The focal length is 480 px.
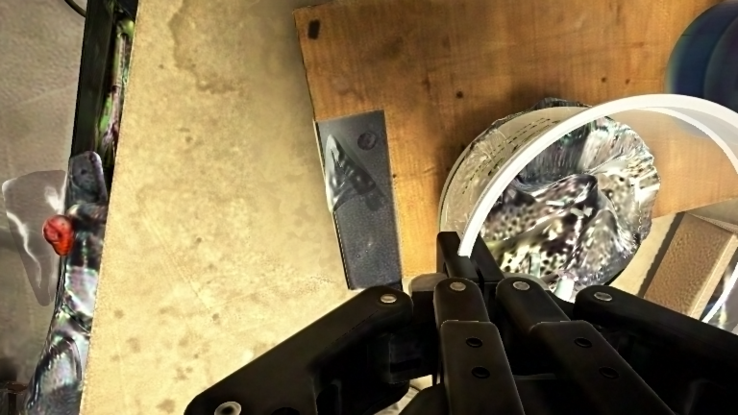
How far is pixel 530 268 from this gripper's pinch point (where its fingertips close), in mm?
32

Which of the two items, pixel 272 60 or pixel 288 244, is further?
pixel 288 244

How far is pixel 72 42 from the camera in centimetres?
101.8

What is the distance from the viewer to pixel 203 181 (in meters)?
0.239

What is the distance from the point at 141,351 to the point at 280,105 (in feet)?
0.515

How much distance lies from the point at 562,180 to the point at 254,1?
15.5 cm

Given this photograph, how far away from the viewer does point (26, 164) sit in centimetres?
108.3

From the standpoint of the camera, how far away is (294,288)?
10.45 inches

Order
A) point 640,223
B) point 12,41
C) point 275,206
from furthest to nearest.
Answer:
point 12,41, point 275,206, point 640,223

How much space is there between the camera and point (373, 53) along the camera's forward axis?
209 mm

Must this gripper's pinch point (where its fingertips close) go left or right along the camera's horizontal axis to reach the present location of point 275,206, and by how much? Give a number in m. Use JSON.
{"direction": "left", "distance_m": 0.080}

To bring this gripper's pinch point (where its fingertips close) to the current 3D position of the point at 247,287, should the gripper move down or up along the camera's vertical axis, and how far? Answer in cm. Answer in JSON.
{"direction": "down", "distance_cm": 2.6}

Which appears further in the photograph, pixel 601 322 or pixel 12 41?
pixel 12 41

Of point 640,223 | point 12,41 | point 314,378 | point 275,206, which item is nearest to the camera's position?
point 314,378

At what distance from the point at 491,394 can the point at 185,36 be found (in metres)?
0.204

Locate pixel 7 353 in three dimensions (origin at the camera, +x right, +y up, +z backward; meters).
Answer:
(-0.929, -0.376, -1.222)

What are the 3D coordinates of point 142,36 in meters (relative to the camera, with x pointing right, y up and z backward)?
(-0.102, 0.077, -0.214)

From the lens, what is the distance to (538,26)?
216 mm

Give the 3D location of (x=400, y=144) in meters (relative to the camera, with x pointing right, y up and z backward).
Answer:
(0.015, 0.030, -0.225)

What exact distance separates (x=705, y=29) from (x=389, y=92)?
0.146 metres

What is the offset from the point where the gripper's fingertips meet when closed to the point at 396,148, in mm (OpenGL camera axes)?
(-18, 46, -57)

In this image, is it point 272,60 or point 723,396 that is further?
point 272,60

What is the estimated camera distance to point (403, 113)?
220 millimetres

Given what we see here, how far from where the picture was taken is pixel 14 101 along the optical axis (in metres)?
1.038

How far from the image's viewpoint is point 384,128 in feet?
0.727

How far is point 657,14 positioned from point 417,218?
0.483 feet

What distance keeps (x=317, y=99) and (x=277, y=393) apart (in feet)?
0.497
